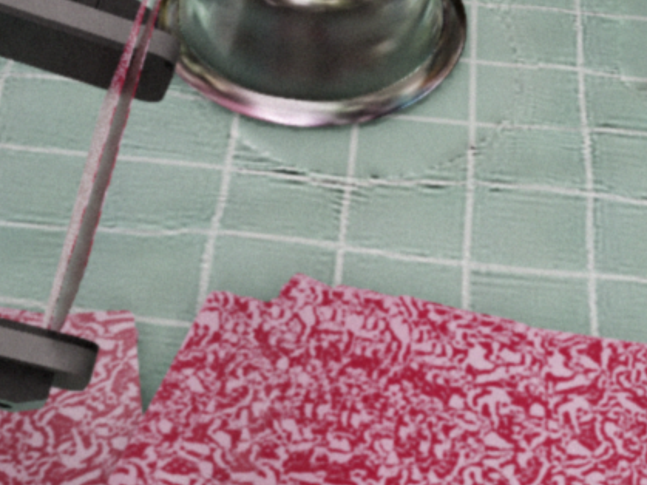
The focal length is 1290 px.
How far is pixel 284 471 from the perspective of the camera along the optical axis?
1.347 ft

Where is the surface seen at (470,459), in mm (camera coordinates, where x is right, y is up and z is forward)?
(48, -71, 418)

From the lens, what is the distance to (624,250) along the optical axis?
486 mm

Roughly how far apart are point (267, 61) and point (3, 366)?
29.8 centimetres

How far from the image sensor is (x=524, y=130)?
1.717 ft

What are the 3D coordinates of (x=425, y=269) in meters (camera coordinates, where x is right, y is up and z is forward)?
(0.038, -0.010, 0.477)

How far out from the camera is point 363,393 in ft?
1.42

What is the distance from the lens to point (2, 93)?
523 mm

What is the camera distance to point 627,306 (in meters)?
0.47

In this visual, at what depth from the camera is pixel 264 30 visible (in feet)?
1.68

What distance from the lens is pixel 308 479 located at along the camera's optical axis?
409 mm
